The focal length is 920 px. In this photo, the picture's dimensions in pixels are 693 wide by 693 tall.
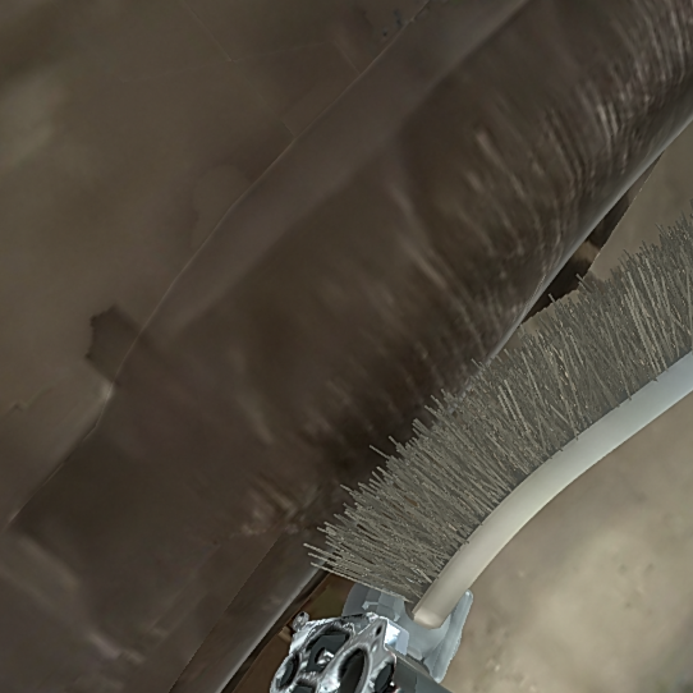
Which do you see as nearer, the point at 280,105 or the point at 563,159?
the point at 280,105

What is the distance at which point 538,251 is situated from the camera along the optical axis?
0.262m

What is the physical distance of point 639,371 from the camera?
233 millimetres

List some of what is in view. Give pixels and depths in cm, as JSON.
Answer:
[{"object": "brush", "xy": [673, 368], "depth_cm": 23.2}]

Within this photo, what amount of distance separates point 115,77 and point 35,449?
83 mm

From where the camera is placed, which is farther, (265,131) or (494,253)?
(494,253)

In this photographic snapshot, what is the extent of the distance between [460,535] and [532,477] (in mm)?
23

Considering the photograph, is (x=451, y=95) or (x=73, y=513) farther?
(x=451, y=95)

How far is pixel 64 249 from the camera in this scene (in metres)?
0.203

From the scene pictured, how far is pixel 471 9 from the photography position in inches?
9.04

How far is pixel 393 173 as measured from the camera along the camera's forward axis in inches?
8.95

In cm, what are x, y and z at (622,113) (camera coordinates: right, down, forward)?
(7.6, -6.4, 25.6)

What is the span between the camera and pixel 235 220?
0.711 ft

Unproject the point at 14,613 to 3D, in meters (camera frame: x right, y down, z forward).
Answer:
(-0.074, 0.060, 0.204)

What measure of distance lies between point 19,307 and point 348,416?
0.084 metres

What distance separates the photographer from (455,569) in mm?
227

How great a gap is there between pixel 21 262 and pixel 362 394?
8.8 centimetres

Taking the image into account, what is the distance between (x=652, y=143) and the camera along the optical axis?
28.2 centimetres
